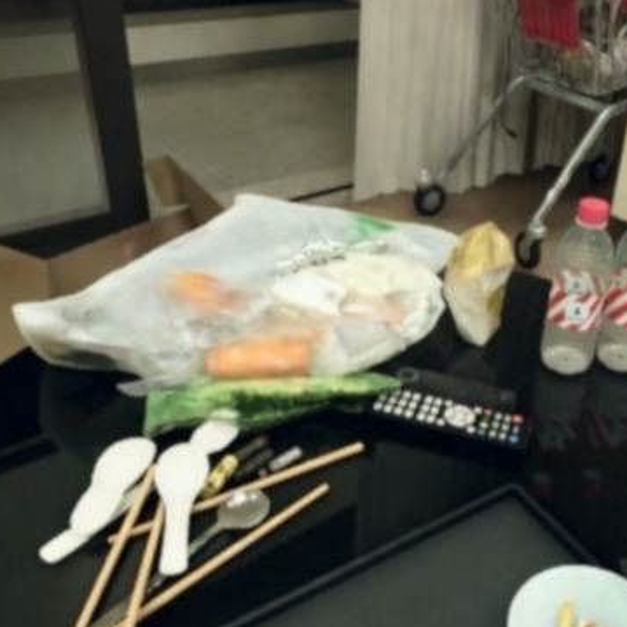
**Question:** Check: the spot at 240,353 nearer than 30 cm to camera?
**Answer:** Nope.

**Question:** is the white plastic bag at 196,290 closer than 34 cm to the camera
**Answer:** Nope.

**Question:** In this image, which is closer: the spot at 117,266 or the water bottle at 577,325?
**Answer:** The water bottle at 577,325.

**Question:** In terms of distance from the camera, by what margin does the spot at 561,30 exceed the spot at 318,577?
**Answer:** 113.9 cm.

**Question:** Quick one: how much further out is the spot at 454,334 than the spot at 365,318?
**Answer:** 13.5 cm.

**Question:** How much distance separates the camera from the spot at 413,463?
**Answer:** 72.9 cm.

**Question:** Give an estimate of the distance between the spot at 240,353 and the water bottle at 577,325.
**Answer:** 36.3 cm.

